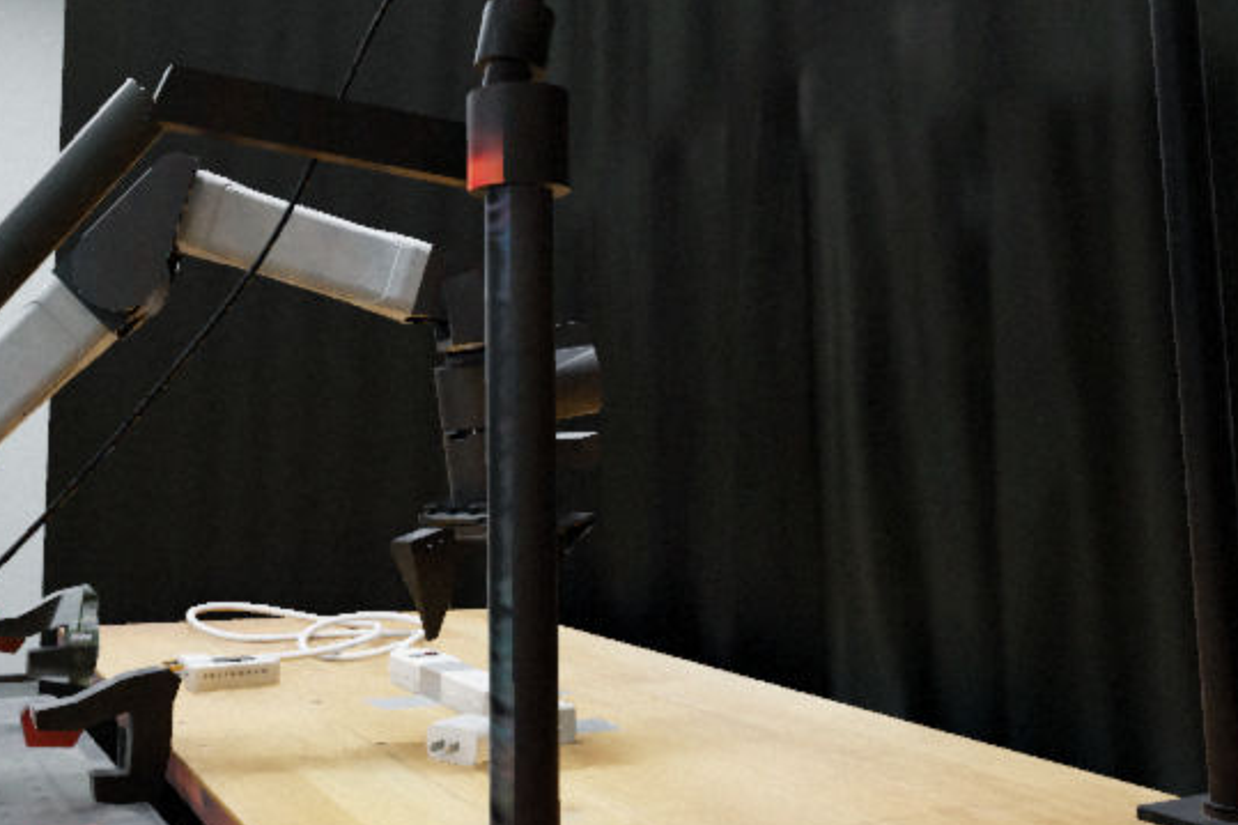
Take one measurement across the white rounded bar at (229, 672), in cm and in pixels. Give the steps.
True size ≈ 8.9 cm
Opposite edges: (183, 677), (279, 668)
Size in the image = √((279 − 183)² + (677 − 668)²) = 96 px
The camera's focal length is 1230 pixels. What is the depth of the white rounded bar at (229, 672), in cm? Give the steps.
Distance from the camera = focal length × true size / size in the image = 1230 × 8.9 / 96 = 114.0 cm
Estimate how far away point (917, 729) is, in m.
1.01
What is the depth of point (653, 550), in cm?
144.0
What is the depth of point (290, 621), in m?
1.57
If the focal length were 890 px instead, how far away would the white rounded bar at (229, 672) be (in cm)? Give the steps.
Distance from the camera = focal length × true size / size in the image = 890 × 8.9 / 96 = 82.5 cm
